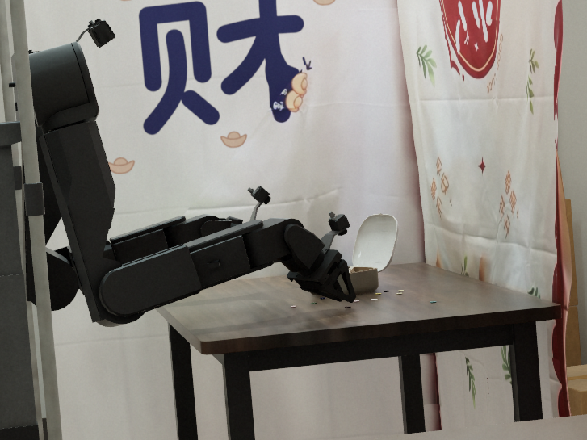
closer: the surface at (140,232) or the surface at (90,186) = surface at (90,186)
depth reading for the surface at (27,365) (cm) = 337
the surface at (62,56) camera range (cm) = 318
